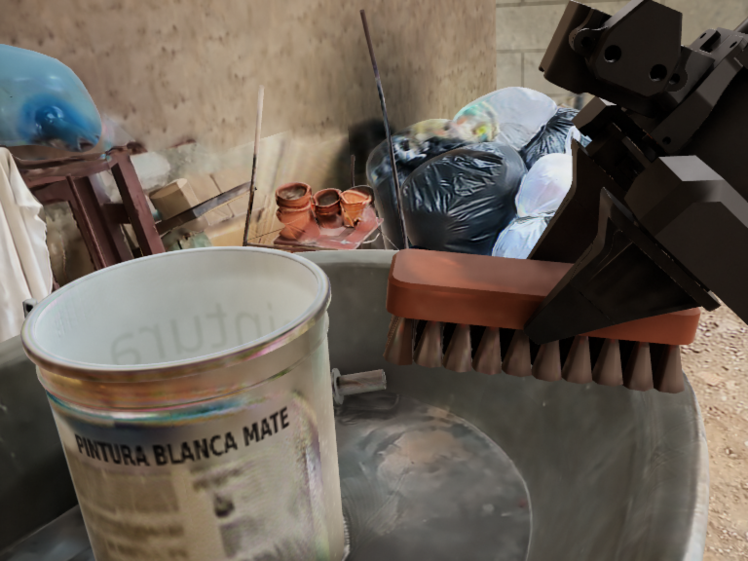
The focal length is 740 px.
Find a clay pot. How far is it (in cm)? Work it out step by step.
Position in the image: (323, 202)
Edge pixels: (325, 189), (329, 228)
Apparent span = √((329 − 325)² + (228 − 189)²) = 39 px
True span ≈ 11.1 cm
Depth = focal length × true span ÷ apparent span = 740 × 11.1 ÷ 39 = 210.6 cm
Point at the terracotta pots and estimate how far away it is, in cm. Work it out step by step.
Position in the image: (307, 229)
Edge pixels: (289, 182), (302, 243)
Apparent span = √((302 − 289)² + (243 − 182)²) = 62 px
True span ≈ 16.1 cm
Depth = focal length × true span ÷ apparent span = 740 × 16.1 ÷ 62 = 192.2 cm
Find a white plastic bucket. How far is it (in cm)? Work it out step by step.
Position in the image: (185, 416)
Edge pixels: (52, 415), (332, 400)
Apparent span = √((332 − 52)² + (415 − 400)²) = 280 px
True span ≈ 15.5 cm
Depth = focal length × true span ÷ apparent span = 740 × 15.5 ÷ 280 = 41.0 cm
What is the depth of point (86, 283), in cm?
47.9
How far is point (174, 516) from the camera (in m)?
0.398
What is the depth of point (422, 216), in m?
2.237
